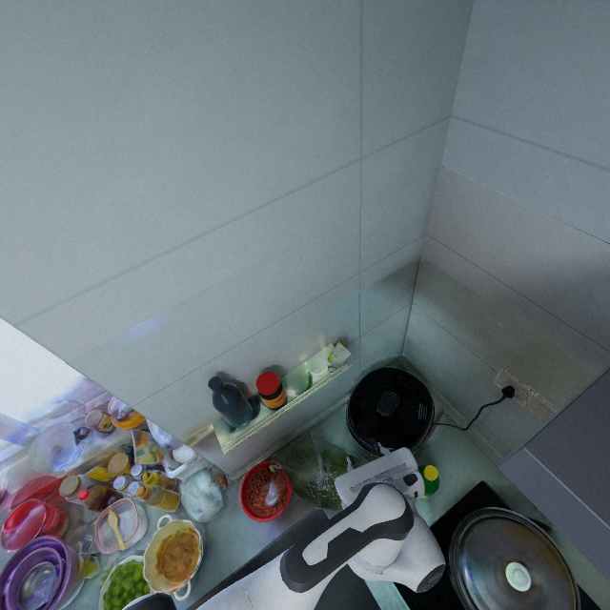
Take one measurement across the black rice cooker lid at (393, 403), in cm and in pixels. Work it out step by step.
Real span ≈ 29.4 cm
Edges: (370, 451), (410, 372)
Span in pixels = sqrt((410 - 370)^2 + (451 - 372)^2) = 89 px
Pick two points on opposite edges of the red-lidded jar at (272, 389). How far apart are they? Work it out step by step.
Real span ≈ 6.2 cm
Edges: (260, 396), (282, 385)
Span in pixels = sqrt((282 - 260)^2 + (396 - 385)^2) = 25 px
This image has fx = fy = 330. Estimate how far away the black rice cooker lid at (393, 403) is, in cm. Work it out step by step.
Distance = focal length * real span / span in pixels = 330 * 29.4 / 89 = 109.0 cm
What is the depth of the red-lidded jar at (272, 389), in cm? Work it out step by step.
Distance = focal length * real span / span in pixels = 330 * 6.2 / 25 = 81.8 cm
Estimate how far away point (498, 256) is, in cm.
72.1
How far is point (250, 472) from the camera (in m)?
1.17
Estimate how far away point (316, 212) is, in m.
0.61
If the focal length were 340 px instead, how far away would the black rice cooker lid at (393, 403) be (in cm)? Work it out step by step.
Distance = focal length * real span / span in pixels = 340 * 29.4 / 89 = 112.3 cm
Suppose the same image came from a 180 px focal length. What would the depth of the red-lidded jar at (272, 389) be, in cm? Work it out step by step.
Distance = focal length * real span / span in pixels = 180 * 6.2 / 25 = 44.6 cm
